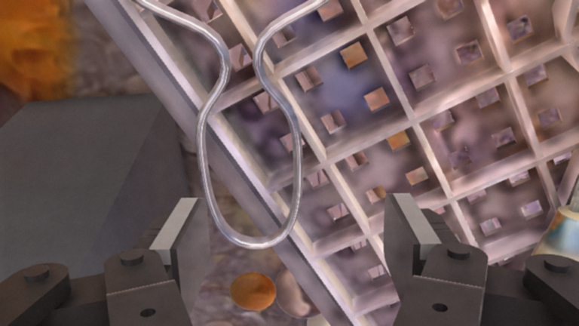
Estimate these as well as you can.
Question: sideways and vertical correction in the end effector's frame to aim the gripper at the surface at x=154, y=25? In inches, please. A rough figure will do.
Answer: 2 inches left, 2 inches up

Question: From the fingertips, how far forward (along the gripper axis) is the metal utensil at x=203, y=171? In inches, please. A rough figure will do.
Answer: about 2 inches

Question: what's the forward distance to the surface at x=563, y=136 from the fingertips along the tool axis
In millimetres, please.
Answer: about 66 millimetres

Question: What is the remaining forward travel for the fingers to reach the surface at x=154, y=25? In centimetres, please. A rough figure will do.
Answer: about 5 centimetres

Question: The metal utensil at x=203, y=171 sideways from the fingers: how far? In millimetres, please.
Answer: 36 millimetres left

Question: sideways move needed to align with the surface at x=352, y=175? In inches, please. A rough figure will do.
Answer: 1 inch right

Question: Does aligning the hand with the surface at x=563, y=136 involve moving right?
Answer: yep

